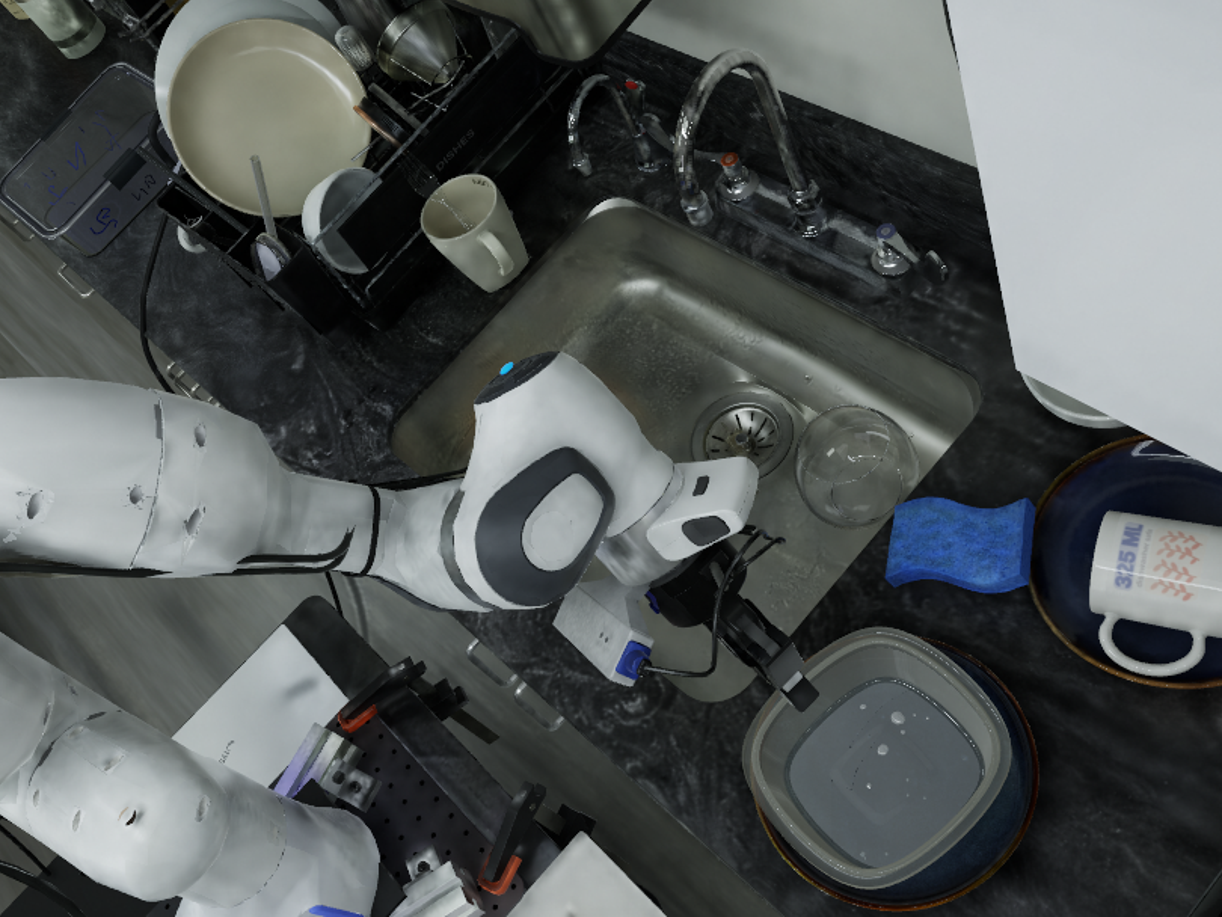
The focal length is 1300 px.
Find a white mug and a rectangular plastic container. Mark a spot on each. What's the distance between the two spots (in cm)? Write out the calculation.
White mug: pixel (1139, 548), depth ~ 96.5 cm
Rectangular plastic container: pixel (798, 756), depth ~ 104.4 cm
Offset in the image plane ~ 29.4 cm
Depth offset = 104.4 - 96.5 = 7.9 cm
Total distance = sqrt(offset in the image plane**2 + depth offset**2) = sqrt(29.4**2 + 7.9**2) = 30.4 cm
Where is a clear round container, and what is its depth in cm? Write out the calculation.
Pixel: (839, 450)
Edge pixels: (813, 513), (892, 419)
Span in pixels = sqrt((892 - 813)**2 + (513 - 419)**2) = 123 px
Physical span ~ 12.0 cm
Depth = focal length * physical span / span in pixels = 1300 * 12.0 / 123 = 126.8 cm
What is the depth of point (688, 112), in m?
1.090
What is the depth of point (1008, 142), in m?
0.514
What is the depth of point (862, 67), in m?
1.188
